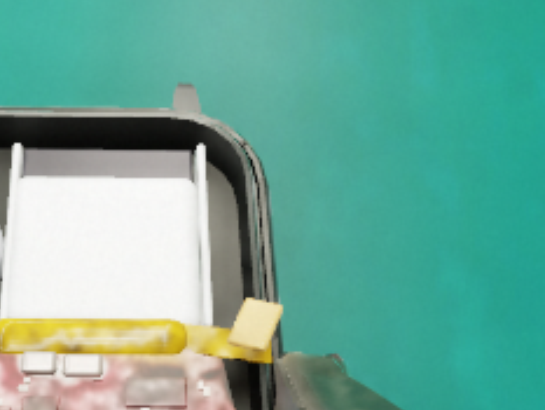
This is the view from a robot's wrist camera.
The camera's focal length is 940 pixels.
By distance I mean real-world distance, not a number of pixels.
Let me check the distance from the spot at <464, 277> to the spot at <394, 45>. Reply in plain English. The actual distance between the spot at <464, 277> and the spot at <394, 45> is close to 4.3 cm.
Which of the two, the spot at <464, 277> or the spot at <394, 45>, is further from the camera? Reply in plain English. Ranking the spot at <464, 277> and the spot at <394, 45> by depth, the farther comes out as the spot at <394, 45>.
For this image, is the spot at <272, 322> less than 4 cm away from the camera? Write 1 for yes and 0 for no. 0
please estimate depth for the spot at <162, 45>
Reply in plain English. Along the camera's viewing axis, the spot at <162, 45> is 15.4 cm out.
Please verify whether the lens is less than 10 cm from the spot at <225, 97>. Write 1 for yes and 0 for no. 0
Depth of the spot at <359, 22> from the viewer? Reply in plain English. In this image, the depth of the spot at <359, 22> is roughly 16.2 cm.
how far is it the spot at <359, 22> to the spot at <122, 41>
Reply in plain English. The distance of the spot at <359, 22> from the spot at <122, 41> is about 4.0 cm.
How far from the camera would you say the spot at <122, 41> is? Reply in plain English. The distance from the camera to the spot at <122, 41> is 15.3 cm.
